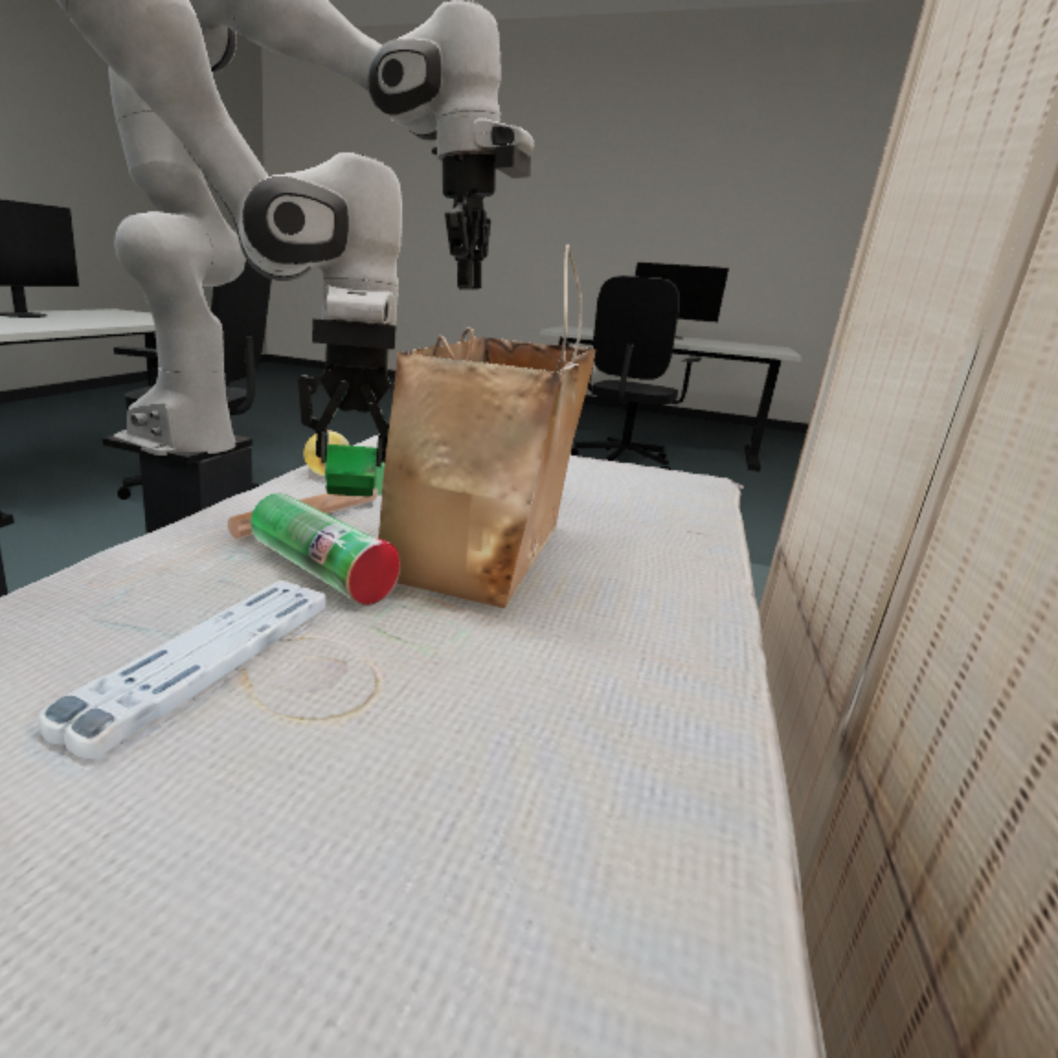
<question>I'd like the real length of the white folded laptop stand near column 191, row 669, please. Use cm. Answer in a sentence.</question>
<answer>The longest side of the white folded laptop stand near column 191, row 669 is approximately 27.7 cm.</answer>
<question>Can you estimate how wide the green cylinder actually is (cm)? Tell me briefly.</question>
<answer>Measured across, the green cylinder comes to 6.6 cm.</answer>
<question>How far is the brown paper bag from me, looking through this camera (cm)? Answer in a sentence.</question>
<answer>Along the camera's viewing axis, the brown paper bag is 68.4 cm out.</answer>
